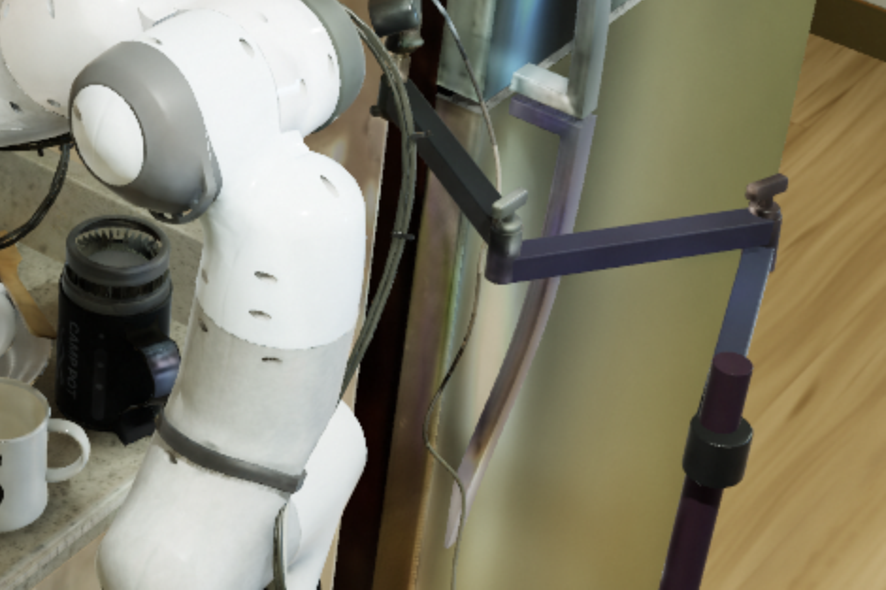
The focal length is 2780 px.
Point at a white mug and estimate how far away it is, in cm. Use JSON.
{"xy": [10, 413], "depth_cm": 245.3}
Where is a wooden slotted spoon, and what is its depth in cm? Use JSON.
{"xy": [21, 296], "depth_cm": 262.4}
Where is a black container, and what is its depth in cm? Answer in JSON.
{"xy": [106, 328], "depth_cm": 247.7}
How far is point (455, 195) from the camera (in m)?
2.198
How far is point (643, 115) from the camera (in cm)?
275.0
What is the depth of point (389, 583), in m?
2.763
